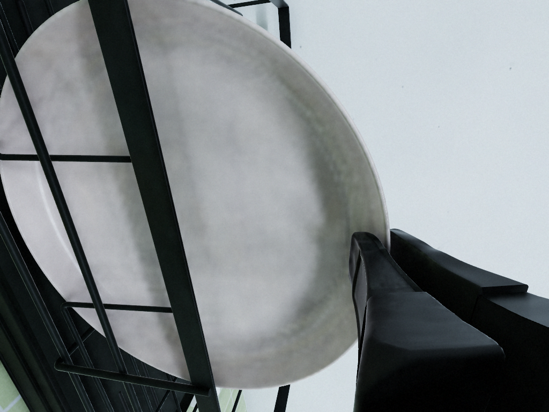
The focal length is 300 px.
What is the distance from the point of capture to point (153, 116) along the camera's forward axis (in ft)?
0.317

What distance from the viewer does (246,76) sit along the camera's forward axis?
11.6 centimetres

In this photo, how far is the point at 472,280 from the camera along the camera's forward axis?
0.243 ft

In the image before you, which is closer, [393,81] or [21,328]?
[21,328]

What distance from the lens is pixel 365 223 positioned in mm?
122

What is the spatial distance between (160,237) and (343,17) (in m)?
0.346

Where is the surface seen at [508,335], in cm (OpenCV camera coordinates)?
(4.8, 2.7, 6.3)

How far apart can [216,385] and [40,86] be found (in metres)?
0.170

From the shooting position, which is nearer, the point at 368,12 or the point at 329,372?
the point at 368,12

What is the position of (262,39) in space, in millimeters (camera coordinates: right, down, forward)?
(-4, -52, 96)

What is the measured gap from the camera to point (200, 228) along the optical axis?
15.1 cm

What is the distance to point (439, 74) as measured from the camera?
34.7 cm

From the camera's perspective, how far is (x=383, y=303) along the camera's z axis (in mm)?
66

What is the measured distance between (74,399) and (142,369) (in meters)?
0.072

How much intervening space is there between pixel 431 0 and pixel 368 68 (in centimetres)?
8.7

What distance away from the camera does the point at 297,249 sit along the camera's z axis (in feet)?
0.461

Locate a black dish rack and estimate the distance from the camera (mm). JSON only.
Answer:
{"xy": [123, 46], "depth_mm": 89}
